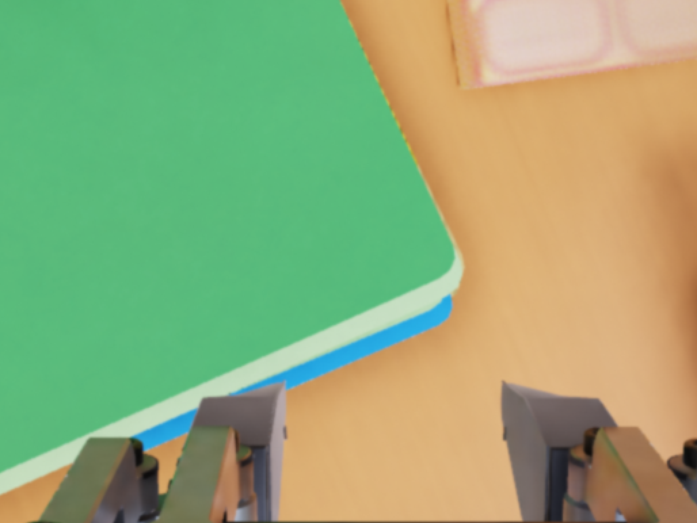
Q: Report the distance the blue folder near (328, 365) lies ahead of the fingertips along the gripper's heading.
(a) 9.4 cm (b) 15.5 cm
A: a
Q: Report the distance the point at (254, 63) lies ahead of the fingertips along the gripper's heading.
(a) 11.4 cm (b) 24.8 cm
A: a
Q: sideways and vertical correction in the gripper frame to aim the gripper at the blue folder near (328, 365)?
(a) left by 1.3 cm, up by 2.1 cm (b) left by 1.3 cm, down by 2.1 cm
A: b
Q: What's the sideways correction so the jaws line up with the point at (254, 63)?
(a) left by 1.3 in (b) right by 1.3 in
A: a
